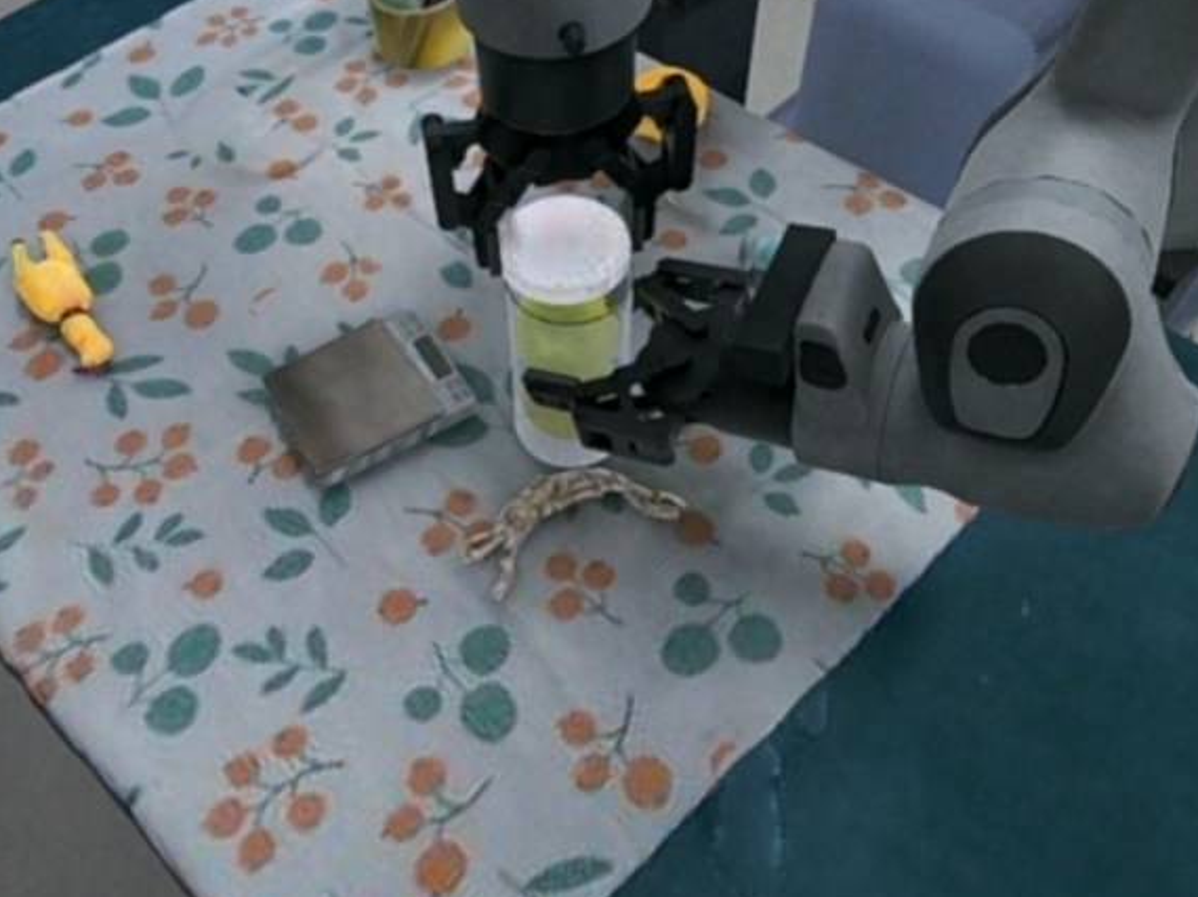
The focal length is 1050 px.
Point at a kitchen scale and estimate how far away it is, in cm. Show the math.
Pixel: (349, 416)
Opposite edges: (290, 433), (446, 355)
Size in pixels = √((446 - 290)² + (433 - 355)²) = 174 px
Physical size ≈ 12.4 cm
Depth = focal length · physical size / size in pixels = 1050 · 12.4 / 174 = 74.8 cm
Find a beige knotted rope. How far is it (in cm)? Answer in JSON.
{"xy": [539, 503], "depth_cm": 69.3}
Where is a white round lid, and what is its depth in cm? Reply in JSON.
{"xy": [585, 246], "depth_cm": 59.5}
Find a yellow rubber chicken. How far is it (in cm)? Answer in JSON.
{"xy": [57, 290], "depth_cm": 80.2}
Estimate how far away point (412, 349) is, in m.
0.766
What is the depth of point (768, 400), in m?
0.564
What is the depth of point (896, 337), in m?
0.541
